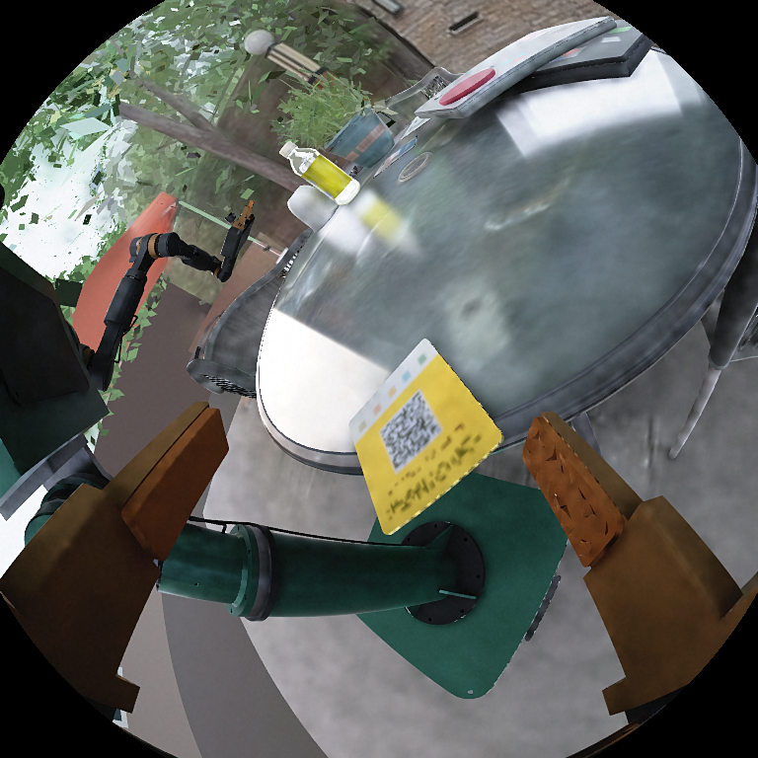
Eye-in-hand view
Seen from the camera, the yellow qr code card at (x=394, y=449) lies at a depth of 0.159 m.
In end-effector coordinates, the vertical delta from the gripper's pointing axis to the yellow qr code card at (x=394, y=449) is 0.061 m down.
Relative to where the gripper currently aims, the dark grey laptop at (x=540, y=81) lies 0.192 m right and 0.280 m up.
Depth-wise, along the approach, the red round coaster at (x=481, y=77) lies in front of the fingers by 0.272 m.
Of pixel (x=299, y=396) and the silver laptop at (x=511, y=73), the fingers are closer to pixel (x=299, y=396).
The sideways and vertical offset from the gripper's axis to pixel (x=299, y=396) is 0.076 m left and 0.094 m down.
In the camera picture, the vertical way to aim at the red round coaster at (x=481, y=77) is up.
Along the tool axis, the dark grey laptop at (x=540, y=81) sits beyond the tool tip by 0.253 m.
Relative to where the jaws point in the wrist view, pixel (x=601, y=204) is 0.081 m up.
